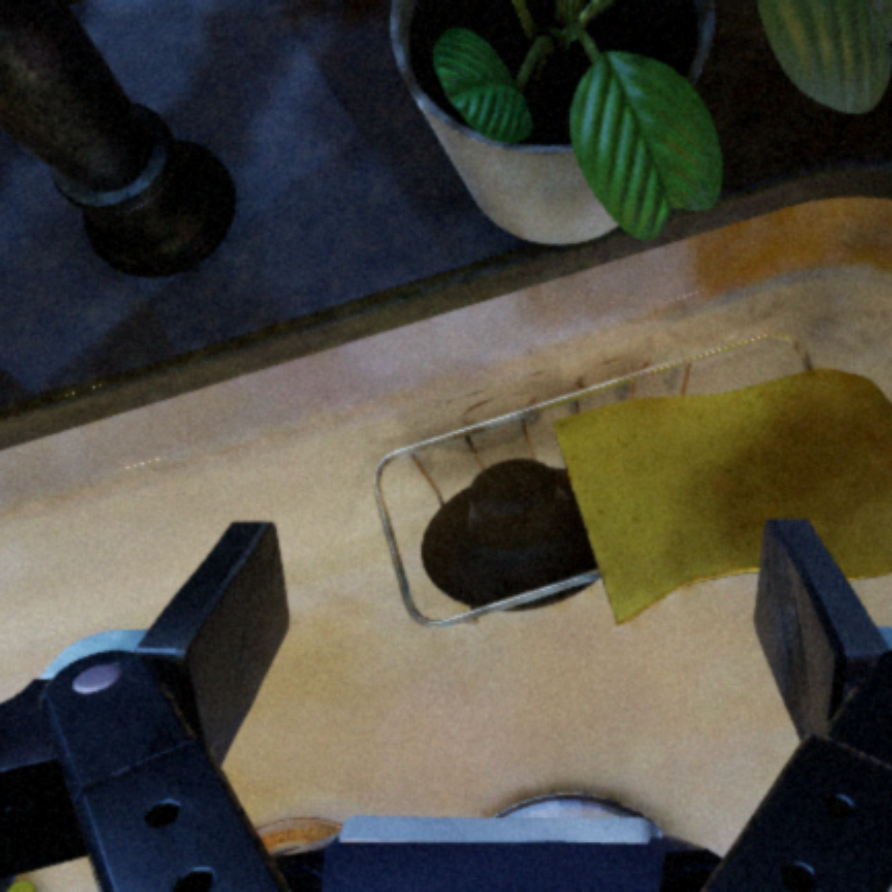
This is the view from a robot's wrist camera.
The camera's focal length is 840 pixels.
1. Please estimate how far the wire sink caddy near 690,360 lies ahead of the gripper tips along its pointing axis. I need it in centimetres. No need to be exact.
Approx. 17 cm.
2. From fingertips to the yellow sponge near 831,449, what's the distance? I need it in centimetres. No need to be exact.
Approx. 18 cm.
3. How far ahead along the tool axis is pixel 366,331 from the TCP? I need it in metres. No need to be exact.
Approx. 0.13 m.
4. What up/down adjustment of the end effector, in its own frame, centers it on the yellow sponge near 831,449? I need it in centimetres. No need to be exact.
4 cm down.
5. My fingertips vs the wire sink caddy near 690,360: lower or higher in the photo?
Lower.
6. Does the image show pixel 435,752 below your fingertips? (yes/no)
Yes.
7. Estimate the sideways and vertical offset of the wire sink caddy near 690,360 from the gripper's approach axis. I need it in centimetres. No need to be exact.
6 cm right, then 2 cm down.
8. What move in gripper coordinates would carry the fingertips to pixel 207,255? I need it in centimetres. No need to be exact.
10 cm left, then 3 cm up, then 13 cm forward.
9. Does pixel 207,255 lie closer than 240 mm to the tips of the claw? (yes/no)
Yes.
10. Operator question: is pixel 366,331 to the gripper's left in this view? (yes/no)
Yes.
